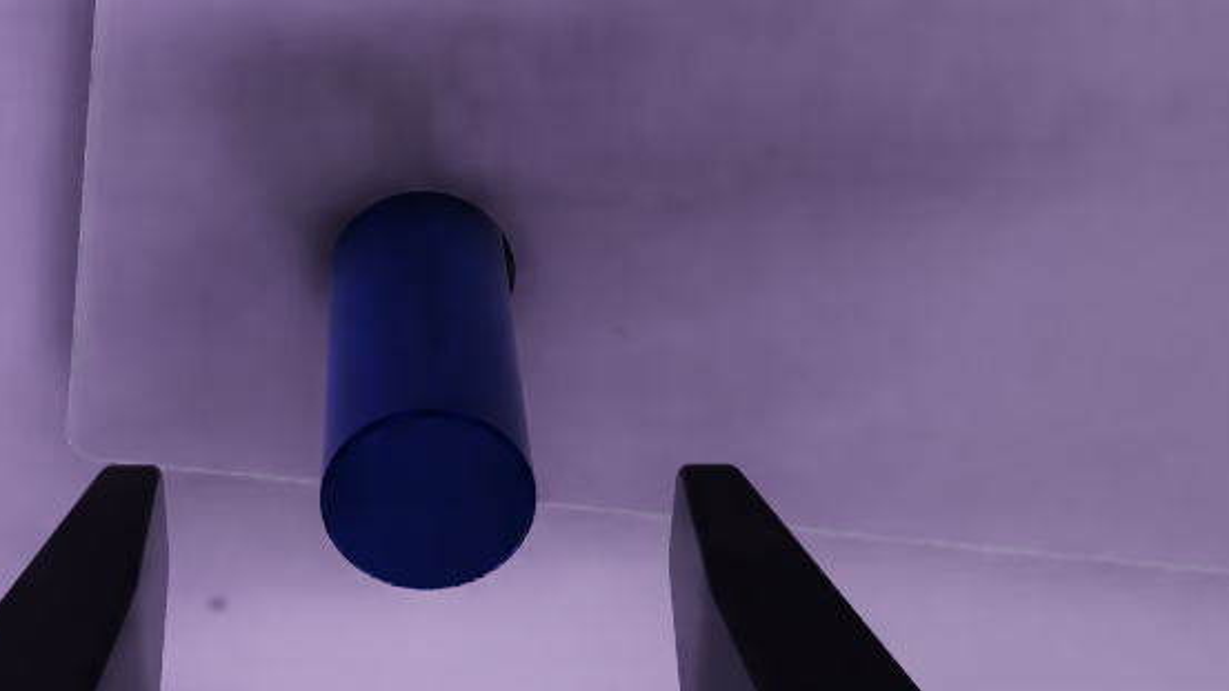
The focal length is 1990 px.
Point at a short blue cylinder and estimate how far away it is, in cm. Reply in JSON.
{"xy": [410, 298], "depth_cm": 16.1}
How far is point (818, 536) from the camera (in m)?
0.209
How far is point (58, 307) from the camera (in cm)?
19.8
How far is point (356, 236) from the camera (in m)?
0.175
